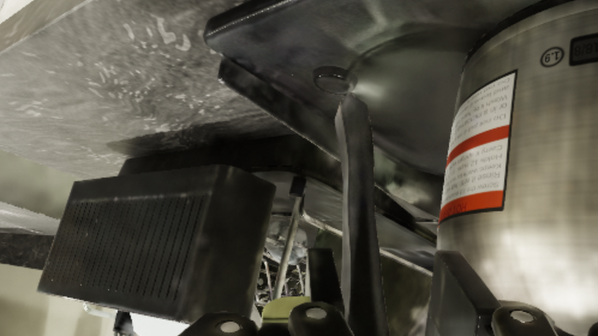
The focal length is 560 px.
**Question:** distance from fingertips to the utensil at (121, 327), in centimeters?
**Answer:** 37.9 centimeters.

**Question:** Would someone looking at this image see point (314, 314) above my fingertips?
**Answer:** No.

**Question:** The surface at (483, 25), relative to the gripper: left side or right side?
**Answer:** Right.

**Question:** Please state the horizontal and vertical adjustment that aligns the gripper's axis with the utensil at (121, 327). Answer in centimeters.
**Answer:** 16.8 centimeters to the left and 18.2 centimeters down.

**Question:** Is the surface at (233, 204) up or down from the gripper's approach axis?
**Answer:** Down.

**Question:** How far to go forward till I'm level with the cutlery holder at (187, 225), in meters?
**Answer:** 0.220 meters.

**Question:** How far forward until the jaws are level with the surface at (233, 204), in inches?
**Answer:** 8.6 inches.

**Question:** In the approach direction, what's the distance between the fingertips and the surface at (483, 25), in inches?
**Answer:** 3.3 inches.

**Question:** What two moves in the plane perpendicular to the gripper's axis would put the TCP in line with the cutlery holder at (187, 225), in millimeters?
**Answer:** 96 millimeters to the left and 65 millimeters down.

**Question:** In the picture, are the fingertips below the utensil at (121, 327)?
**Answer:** No.

